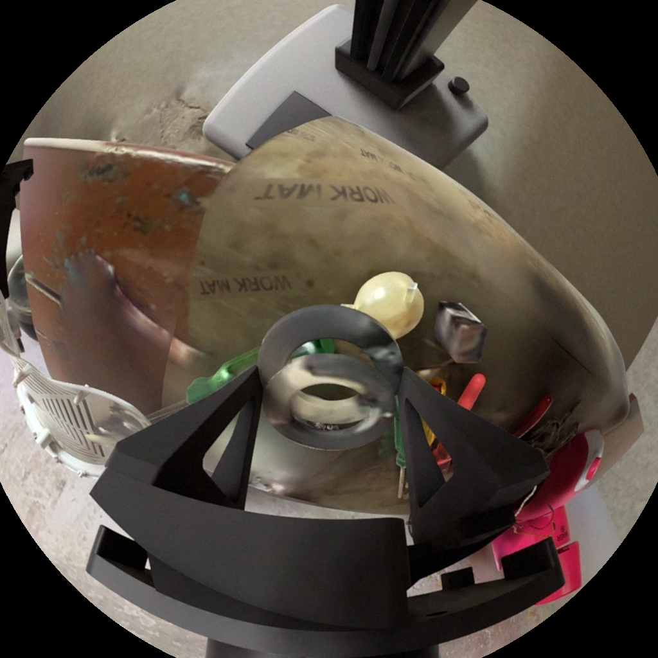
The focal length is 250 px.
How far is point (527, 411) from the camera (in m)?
0.214
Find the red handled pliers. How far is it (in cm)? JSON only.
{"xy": [536, 417], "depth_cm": 19.8}
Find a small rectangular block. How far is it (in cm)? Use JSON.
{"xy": [464, 336], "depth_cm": 12.4}
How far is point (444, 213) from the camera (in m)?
0.167
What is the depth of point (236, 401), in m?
0.083
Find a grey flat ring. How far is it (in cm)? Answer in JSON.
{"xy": [281, 403], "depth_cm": 11.5}
